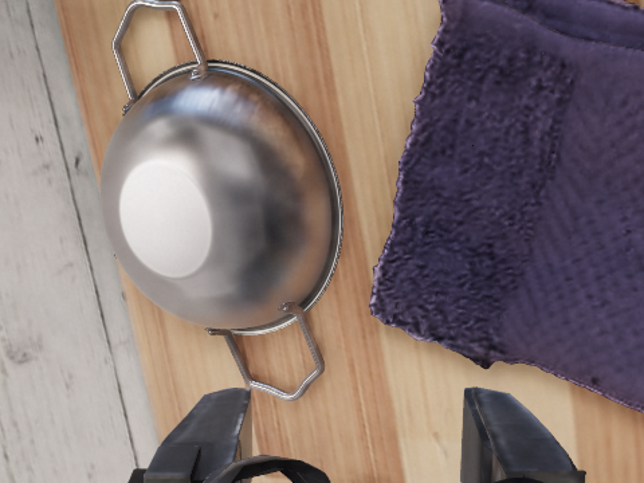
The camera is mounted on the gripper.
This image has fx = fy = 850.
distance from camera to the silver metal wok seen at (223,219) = 264 millimeters.
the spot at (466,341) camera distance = 254 millimeters.
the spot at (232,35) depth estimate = 280 millimeters.
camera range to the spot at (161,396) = 341 millimeters.
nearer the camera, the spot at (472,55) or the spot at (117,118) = The spot at (472,55).
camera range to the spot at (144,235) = 281 millimeters.
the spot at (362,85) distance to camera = 260 millimeters.
